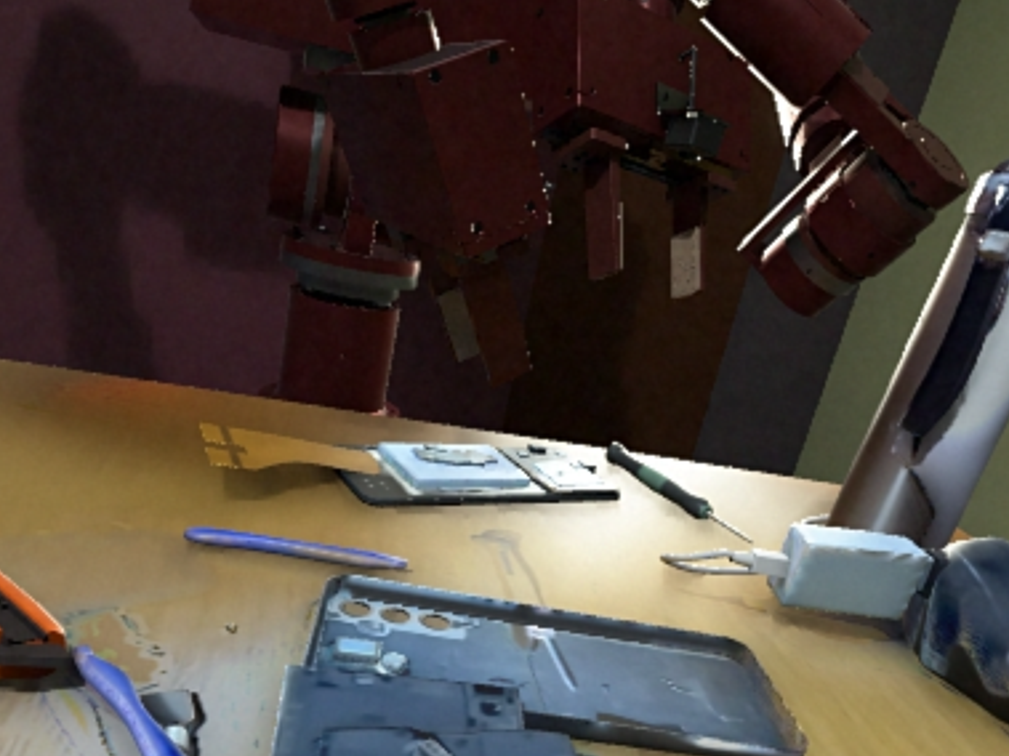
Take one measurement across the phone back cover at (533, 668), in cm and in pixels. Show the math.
Real span ≈ 17.7 cm
Endpoints: (311, 631), (790, 711)
Span in the image = √((790 - 311)² + (711 - 631)²) = 486 px
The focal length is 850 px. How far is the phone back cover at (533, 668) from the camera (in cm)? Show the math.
Depth = focal length · real span / span in the image = 850 · 17.7 / 486 = 31.0 cm
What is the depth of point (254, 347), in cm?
113.9
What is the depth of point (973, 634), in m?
0.357
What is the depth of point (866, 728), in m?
0.326
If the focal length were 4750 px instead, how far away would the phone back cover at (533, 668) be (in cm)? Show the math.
Depth = focal length · real span / span in the image = 4750 · 17.7 / 486 = 173.0 cm
